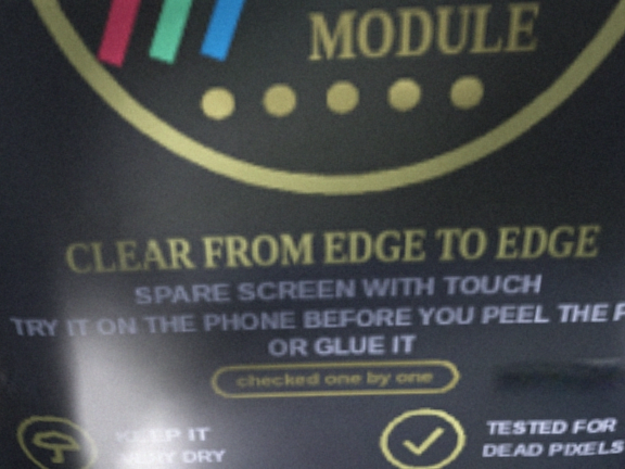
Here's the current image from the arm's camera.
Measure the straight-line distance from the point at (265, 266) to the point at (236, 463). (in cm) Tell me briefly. They're about 2.7 cm apart.
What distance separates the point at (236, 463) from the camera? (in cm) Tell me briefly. Close to 9.6 cm.
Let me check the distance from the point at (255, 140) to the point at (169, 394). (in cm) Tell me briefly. 3.2 cm
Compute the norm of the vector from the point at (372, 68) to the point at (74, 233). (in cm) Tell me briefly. 3.3 cm or so.
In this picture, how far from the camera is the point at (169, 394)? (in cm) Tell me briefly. It's roughly 9.1 cm from the lens.
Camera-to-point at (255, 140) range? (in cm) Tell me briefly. Close to 7.6 cm.
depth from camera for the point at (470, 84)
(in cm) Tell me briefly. Depth: 7.3 cm.
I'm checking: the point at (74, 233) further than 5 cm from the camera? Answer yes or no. yes
